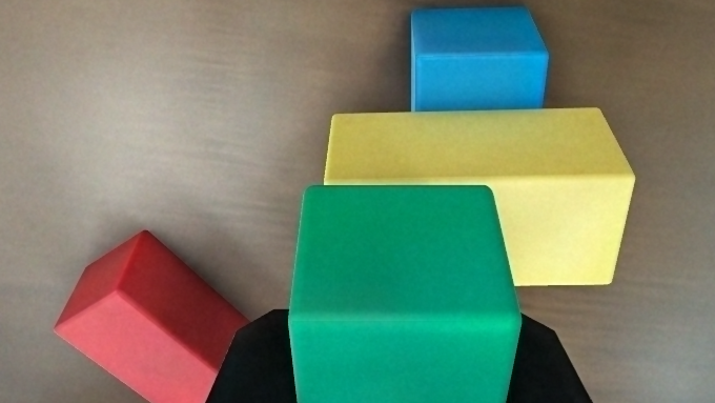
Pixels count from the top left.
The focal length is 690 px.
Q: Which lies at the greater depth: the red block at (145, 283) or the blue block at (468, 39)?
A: red block
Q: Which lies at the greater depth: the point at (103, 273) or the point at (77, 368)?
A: point at (77, 368)
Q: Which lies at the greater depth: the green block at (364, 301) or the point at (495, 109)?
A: point at (495, 109)
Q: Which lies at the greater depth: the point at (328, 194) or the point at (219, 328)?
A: point at (219, 328)
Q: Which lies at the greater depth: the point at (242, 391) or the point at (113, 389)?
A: point at (113, 389)
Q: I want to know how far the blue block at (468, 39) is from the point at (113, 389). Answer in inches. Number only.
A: 7.7
